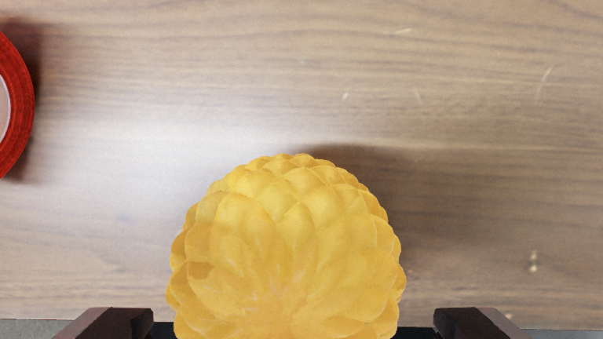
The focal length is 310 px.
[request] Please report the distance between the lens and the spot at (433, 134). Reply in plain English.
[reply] 17.5 centimetres.
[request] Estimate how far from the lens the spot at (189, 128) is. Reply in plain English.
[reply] 17.4 centimetres, roughly.
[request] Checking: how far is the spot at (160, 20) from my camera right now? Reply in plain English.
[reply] 16.8 centimetres from the camera.
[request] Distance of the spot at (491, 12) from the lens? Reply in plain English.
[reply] 16.9 centimetres, roughly.
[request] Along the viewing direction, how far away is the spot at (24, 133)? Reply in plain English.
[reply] Its depth is about 16.8 centimetres.
